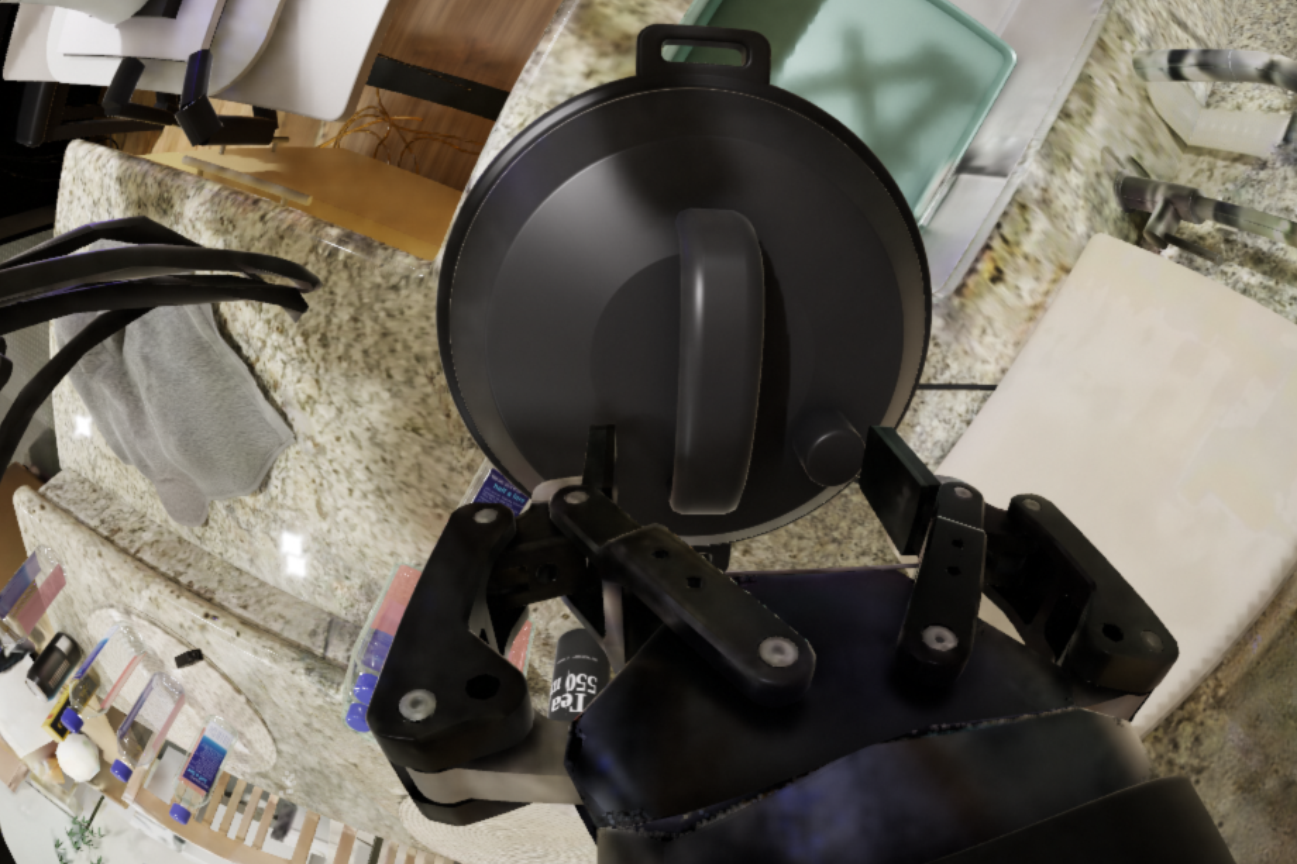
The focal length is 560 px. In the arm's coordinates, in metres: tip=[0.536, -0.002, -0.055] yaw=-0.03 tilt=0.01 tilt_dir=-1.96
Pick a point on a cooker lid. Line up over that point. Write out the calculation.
Cooker lid: at (736, 292)
Spot straight below the gripper: (724, 400)
Offset right in the picture ≈ 0.003 m
Offset up in the picture ≈ 0.038 m
Picture right, in the arm's axes = (cos(yaw), sin(yaw)) = (cos(-0.03), sin(-0.03)) = (1.000, -0.030)
Picture up, in the arm's axes = (-sin(yaw), cos(yaw)) = (0.030, 1.000)
Move = offset right × picture right + offset up × picture up = 0.003 × (1.000, -0.030) + 0.038 × (0.030, 1.000) = (0.004, 0.038) m
Target = tip + move = (0.536, -0.002) + (0.004, 0.038) = (0.540, 0.036) m
Length of the move = √(0.004² + 0.038²) = 0.038 m
Lined up before moving (within 0.02 m)? 0.038 ≥ 0.02, so no
